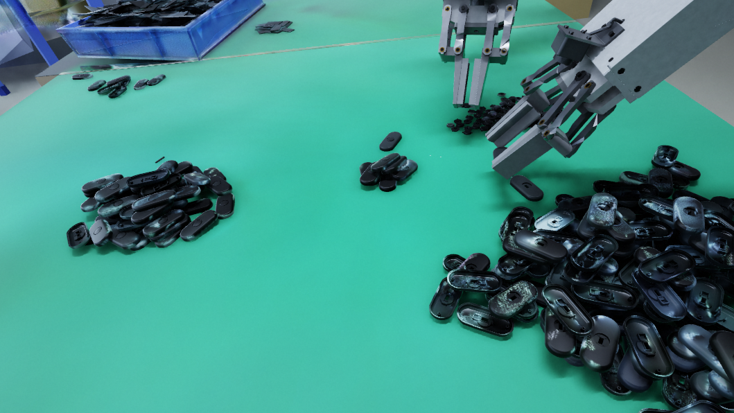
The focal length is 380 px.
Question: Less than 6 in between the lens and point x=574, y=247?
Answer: no

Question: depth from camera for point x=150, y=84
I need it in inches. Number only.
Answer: 31.0

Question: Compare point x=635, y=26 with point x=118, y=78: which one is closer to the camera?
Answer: point x=635, y=26

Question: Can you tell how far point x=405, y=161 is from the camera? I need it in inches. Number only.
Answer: 18.5

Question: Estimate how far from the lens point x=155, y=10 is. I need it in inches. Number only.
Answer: 34.3

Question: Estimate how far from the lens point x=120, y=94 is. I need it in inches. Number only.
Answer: 30.3

